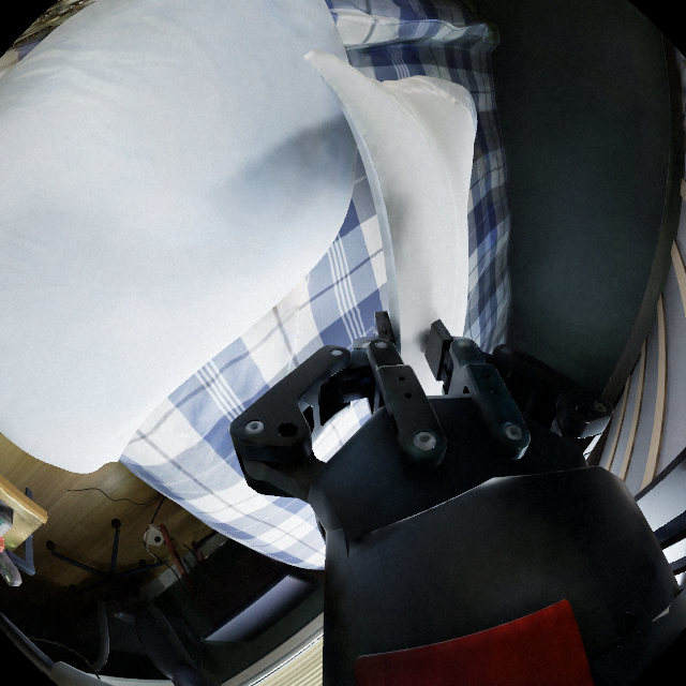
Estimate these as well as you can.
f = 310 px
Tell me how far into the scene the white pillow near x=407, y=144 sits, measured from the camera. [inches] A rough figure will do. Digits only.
3
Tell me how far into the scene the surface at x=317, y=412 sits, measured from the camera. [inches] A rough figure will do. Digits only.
4
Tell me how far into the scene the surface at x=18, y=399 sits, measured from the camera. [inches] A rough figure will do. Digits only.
7
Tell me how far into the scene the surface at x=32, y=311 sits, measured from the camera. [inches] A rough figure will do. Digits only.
7
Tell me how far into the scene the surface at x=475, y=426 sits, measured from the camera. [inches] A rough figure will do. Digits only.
3
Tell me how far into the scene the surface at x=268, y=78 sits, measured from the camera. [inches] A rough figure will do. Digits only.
9
